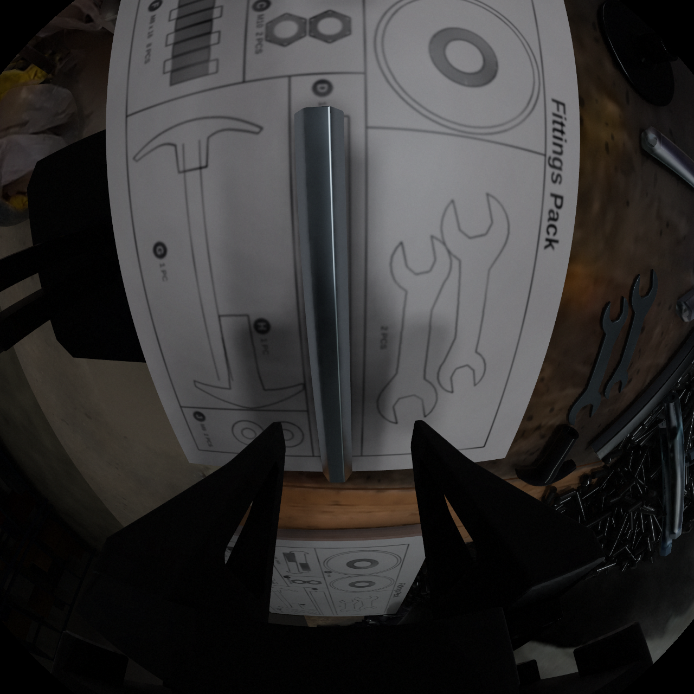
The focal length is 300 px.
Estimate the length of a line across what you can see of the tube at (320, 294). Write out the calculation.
True size ≈ 1.8 cm
Edges: (304, 295), (348, 293)
Size in the image = sqrt((348 - 304)^2 + (295 - 293)^2) = 44 px
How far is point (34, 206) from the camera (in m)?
0.449
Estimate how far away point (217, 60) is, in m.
0.078
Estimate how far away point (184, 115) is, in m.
0.089
